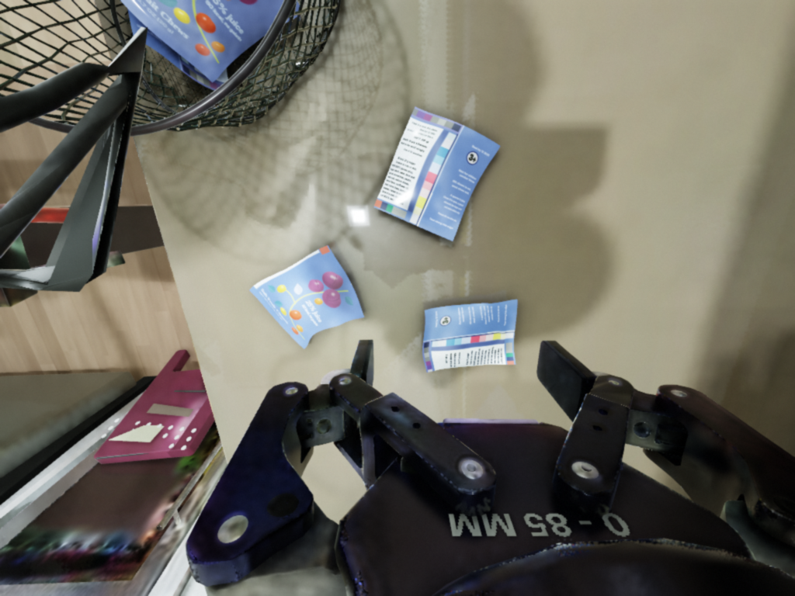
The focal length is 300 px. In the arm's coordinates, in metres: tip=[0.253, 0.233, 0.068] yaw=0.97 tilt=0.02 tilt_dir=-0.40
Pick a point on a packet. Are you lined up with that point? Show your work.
Packet: at (453, 170)
Where the gripper would land: (433, 296)
Gap right in the image ≈ 0.010 m
Gap up in the image ≈ 0.099 m
Image right, in the arm's axes = (cos(yaw), sin(yaw)) = (cos(0.97), sin(0.97)) = (0.565, 0.825)
Image up, in the arm's axes = (-sin(yaw), cos(yaw)) = (-0.825, 0.565)
Move = gap right * image right + gap up * image up = 0.010 * (0.565, 0.825) + 0.099 * (-0.825, 0.565) = (-0.076, 0.064) m
Goal = tip + move = (0.253, 0.233) + (-0.076, 0.064) = (0.177, 0.297) m
Distance to move = sqrt((-0.076)^2 + 0.064^2) = 0.099 m
Lined up (within 0.02 m)? 0.099 >= 0.02, so no
